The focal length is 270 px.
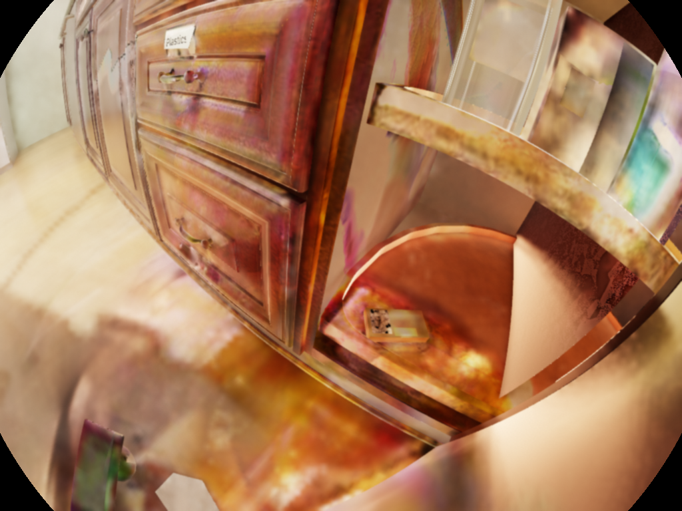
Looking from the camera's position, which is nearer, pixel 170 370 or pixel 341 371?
pixel 341 371

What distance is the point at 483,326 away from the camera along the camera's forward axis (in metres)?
0.40

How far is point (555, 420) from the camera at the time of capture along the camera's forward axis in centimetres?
10.1

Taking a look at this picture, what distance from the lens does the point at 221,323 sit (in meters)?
0.50

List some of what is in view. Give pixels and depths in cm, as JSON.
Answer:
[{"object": "curved shelf", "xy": [435, 128], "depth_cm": 15.4}, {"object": "drawer", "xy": [195, 213], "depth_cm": 33.0}, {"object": "small carton", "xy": [400, 327], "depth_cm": 35.5}]

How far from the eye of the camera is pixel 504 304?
1.458 ft

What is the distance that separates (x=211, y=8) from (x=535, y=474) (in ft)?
1.26

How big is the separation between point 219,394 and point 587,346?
30.33 inches

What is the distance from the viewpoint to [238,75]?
175 millimetres

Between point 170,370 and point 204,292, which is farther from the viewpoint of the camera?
point 204,292

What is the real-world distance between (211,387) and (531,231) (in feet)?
2.49

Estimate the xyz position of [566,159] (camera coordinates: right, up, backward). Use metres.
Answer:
(0.182, 0.078, -0.149)

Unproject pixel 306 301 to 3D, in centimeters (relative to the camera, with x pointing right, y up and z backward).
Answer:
(-3.8, -5.1, -29.3)

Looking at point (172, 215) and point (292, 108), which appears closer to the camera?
point (292, 108)

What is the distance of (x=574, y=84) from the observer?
4.51 inches

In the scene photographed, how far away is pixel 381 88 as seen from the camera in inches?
6.18

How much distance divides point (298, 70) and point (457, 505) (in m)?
0.28

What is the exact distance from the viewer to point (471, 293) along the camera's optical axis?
45.1cm
